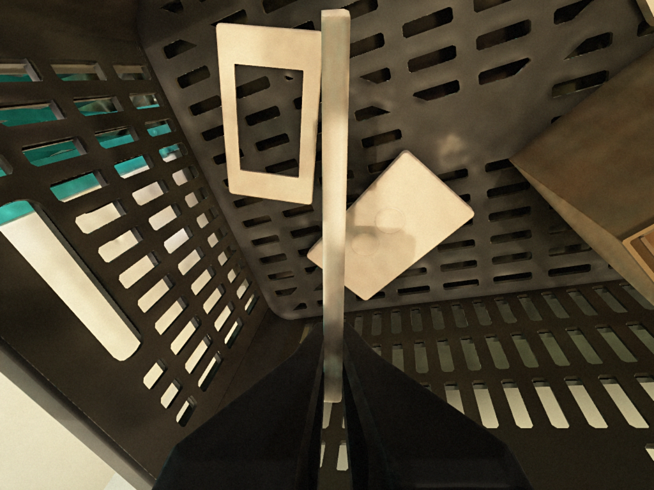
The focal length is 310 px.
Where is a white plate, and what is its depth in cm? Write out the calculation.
Pixel: (382, 244)
Edge pixels: (357, 199), (420, 258)
Apparent span = √((420 - 357)² + (258 - 199)²) = 86 px
Actual span ≈ 7.1 cm
Depth = focal length · actual span / apparent span = 310 · 7.1 / 86 = 25.6 cm
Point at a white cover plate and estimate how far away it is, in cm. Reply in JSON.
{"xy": [335, 157], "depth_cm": 7.9}
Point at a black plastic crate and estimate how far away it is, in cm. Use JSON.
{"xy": [45, 325], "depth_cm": 13.8}
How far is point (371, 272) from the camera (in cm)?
26.4
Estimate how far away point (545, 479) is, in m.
0.16
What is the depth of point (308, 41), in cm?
20.0
